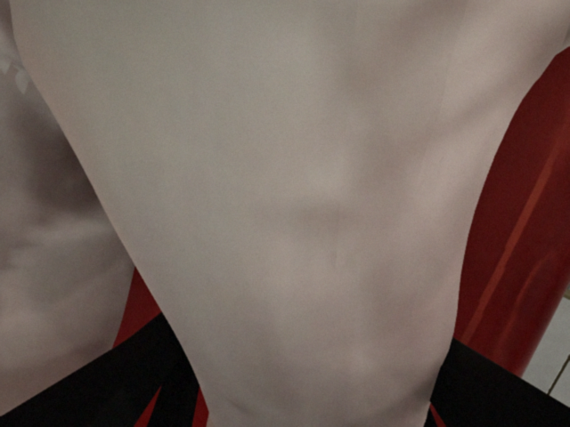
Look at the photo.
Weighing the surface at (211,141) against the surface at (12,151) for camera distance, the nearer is the surface at (211,141).
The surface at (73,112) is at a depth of 0.044 m.
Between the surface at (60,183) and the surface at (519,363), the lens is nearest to the surface at (60,183).
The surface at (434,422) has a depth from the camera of 0.090 m.
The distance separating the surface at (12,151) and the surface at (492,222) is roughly 0.147 m.
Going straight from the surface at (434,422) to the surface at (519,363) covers 0.067 m.
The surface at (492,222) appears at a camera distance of 0.143 m.
